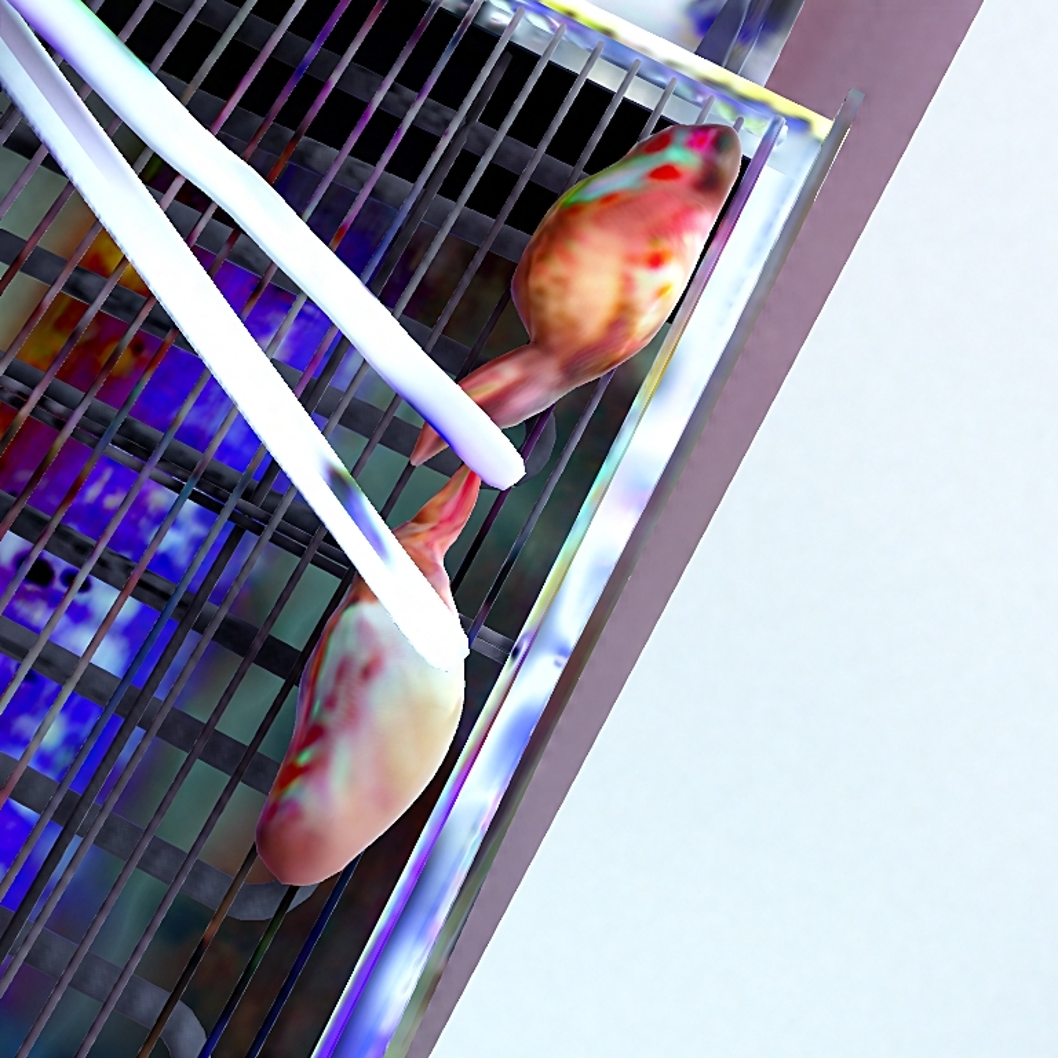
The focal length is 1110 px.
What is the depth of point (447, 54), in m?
0.447
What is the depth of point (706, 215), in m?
0.397
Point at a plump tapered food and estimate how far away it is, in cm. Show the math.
Pixel: (627, 221)
Endpoints: (515, 425), (686, 125)
Apparent span = sqrt((686 - 515)^2 + (425 - 125)^2) = 345 px
True span: about 12.6 cm
Distance from the camera = focal length * true span / apparent span = 1110 * 12.6 / 345 = 40.5 cm
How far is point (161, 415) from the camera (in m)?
0.585
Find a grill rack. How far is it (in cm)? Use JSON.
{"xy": [77, 415], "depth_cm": 40.3}
